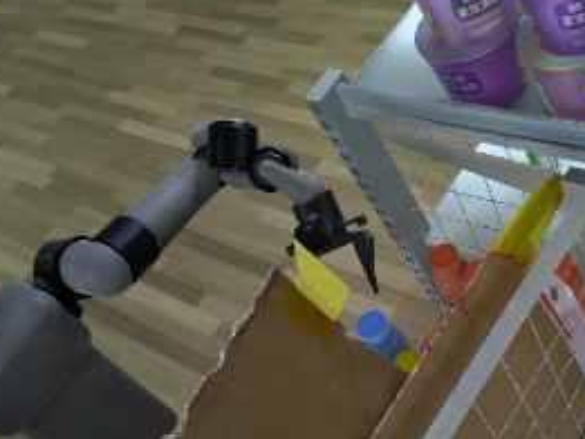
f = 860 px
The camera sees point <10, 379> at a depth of 125.4 centimeters.
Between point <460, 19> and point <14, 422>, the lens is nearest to point <460, 19>.
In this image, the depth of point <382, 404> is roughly 91.3 centimeters.
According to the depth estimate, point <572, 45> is 91.4 centimeters from the camera.
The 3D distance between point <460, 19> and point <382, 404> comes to 44.3 centimeters.
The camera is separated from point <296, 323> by 87.6 centimeters.
